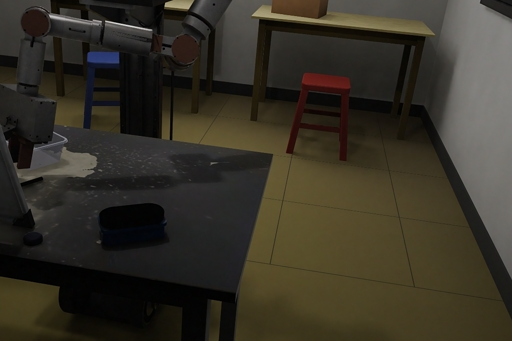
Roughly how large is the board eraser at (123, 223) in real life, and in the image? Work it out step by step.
Real size ≈ 12.2 cm
Edge pixels: (99, 227), (165, 218)
Size in the image = √((165 − 99)² + (227 − 218)²) = 67 px
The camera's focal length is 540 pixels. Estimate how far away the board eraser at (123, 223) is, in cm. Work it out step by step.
Depth = focal length × real size / size in the image = 540 × 12.2 / 67 = 98.3 cm
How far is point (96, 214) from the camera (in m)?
1.07
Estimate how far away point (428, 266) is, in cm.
235.5
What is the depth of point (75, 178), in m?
1.21
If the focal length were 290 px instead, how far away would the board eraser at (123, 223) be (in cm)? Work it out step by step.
Depth = focal length × real size / size in the image = 290 × 12.2 / 67 = 52.8 cm
